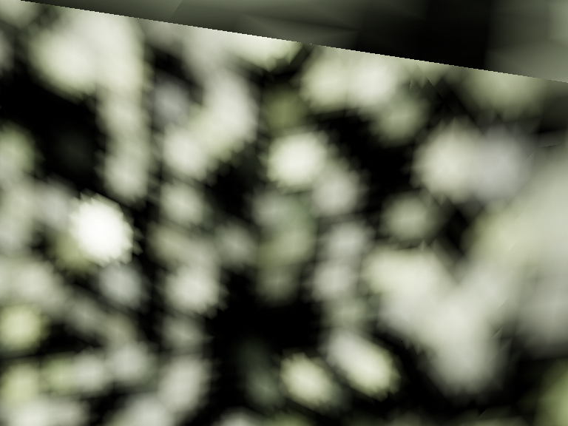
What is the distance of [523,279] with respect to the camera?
397.7 centimetres

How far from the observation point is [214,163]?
156.38 inches

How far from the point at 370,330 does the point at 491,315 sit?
31.7cm

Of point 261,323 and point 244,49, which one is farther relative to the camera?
point 261,323

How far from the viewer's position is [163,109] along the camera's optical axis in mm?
3931

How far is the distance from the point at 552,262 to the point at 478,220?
21.8 centimetres

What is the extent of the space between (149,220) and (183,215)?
3.65 inches

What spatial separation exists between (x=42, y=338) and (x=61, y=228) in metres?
0.346

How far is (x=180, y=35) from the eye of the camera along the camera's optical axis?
151.06 inches

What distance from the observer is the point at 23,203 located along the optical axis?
411.0 centimetres

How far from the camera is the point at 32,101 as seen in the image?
156.62 inches

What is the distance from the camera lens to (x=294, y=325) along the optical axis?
414.0 cm

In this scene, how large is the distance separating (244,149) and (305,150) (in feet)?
0.503

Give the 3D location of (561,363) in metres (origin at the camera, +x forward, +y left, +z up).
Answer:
(4.064, -0.718, -0.389)

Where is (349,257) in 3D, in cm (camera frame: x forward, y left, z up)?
(402.7, -16.7, -11.2)

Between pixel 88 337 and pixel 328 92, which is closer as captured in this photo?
pixel 328 92

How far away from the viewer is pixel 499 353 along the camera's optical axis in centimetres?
408.0

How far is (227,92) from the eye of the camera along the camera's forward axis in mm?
3883

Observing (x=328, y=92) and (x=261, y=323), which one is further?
(x=261, y=323)

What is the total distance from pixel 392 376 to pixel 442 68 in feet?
2.881

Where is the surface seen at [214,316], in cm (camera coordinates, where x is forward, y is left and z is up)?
(416.7, 18.2, -27.4)
